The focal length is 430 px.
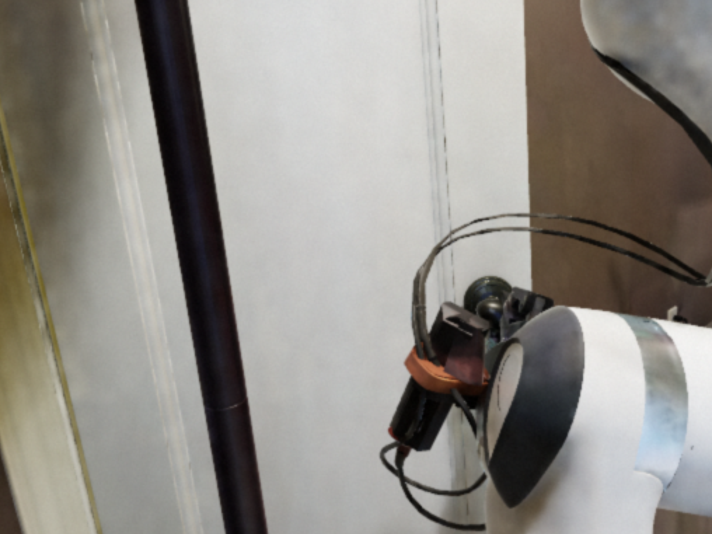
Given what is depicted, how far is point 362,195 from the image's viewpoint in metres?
0.538

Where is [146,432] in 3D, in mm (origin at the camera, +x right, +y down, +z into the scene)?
(-260, 211, 613)

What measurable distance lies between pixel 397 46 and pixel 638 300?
1.372 meters

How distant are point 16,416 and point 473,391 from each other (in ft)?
1.799

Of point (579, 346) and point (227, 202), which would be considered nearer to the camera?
point (579, 346)

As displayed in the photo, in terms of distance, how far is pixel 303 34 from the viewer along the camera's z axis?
50.7 cm

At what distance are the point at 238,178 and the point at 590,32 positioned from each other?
0.425m

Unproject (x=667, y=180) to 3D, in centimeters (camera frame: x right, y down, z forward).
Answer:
(116.5, -32.6, 142.6)

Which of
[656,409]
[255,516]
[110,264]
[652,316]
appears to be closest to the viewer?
[656,409]

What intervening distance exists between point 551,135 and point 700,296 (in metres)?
1.312

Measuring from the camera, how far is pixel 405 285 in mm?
556

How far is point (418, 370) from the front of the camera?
1.106 feet

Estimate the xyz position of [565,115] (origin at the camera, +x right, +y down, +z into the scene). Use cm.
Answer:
(56.9, -41.0, 107.0)

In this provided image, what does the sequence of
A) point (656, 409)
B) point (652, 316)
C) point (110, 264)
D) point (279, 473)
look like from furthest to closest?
point (652, 316) > point (279, 473) > point (110, 264) > point (656, 409)

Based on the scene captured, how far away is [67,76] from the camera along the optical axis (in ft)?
1.742

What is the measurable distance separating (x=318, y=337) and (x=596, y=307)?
1.052m

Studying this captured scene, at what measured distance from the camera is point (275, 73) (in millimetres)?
519

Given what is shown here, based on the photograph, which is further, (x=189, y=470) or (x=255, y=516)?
(x=189, y=470)

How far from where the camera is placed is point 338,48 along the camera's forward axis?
0.507 metres

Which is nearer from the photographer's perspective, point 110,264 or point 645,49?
point 645,49

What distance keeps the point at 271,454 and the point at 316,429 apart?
0.231ft

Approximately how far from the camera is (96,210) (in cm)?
56.0

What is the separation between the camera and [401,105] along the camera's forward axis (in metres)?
0.512
